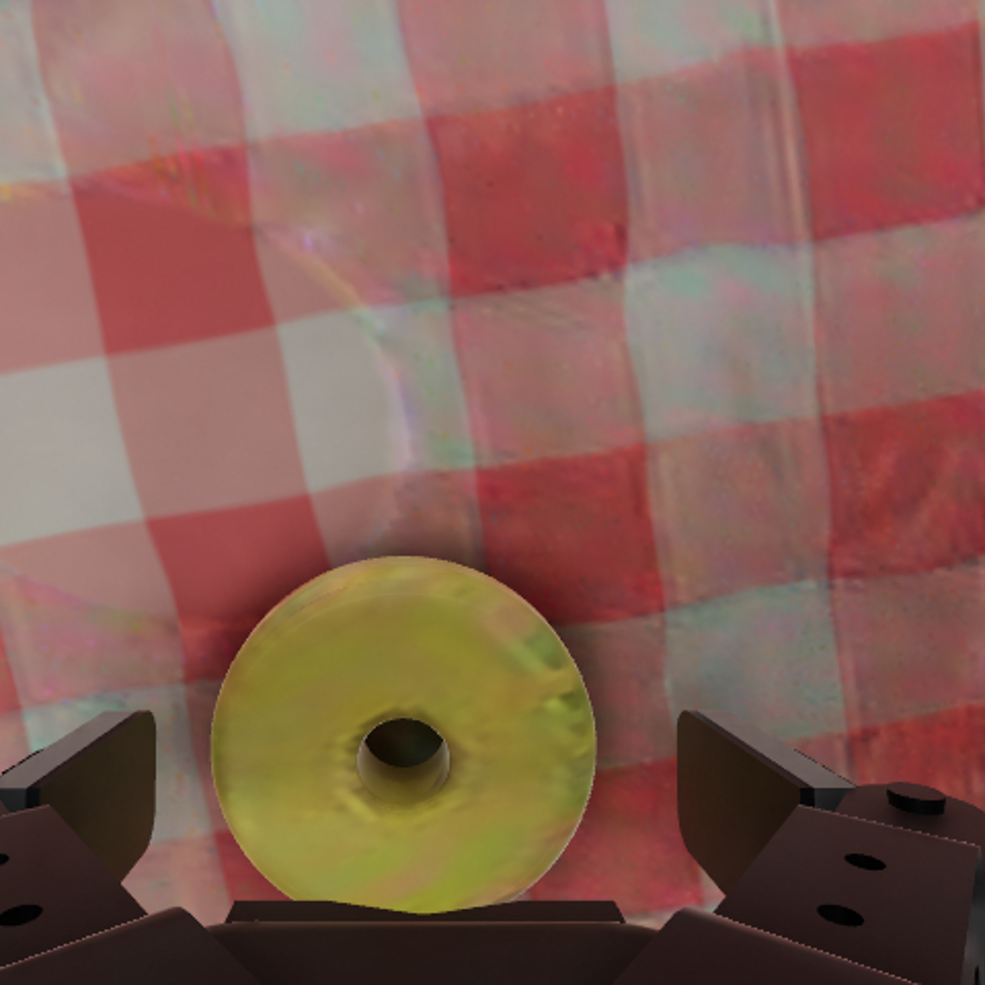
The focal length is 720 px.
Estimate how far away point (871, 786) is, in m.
0.079
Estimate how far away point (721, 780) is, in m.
0.101
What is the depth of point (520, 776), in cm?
12.4
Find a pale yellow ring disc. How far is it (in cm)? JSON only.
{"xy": [431, 858], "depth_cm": 12.6}
